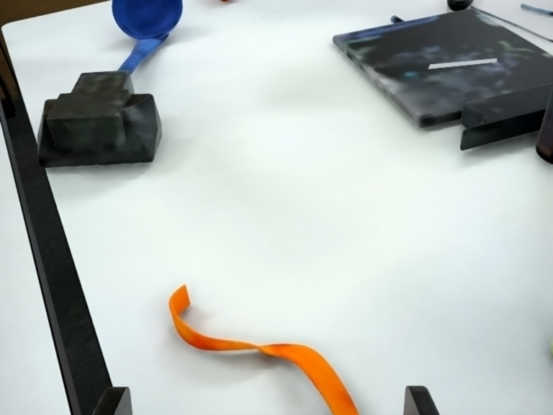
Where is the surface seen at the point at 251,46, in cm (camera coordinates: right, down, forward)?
(-2.9, -18.5, 63.5)

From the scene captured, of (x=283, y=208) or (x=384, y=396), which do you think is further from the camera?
(x=283, y=208)

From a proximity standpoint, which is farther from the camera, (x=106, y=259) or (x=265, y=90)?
(x=265, y=90)

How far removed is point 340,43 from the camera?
1.985ft

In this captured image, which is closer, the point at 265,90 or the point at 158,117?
the point at 158,117

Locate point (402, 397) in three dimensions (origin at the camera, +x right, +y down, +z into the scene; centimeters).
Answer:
(6.6, 9.9, 28.9)

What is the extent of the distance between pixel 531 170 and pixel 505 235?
0.270 feet

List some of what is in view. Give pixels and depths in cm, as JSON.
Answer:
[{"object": "long black bar", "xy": [499, 115], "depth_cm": 45.0}]

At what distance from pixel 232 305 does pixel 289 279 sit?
41mm

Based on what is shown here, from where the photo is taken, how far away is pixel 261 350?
0.305 metres

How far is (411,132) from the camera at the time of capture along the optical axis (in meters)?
0.479

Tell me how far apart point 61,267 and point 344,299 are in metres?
1.255

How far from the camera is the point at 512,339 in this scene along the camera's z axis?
0.312m

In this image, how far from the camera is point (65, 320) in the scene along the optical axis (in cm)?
130.1

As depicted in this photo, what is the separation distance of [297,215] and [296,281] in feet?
0.213

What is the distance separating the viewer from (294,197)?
420 mm

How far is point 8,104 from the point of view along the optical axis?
70.3 centimetres

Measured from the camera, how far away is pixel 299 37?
0.646 meters
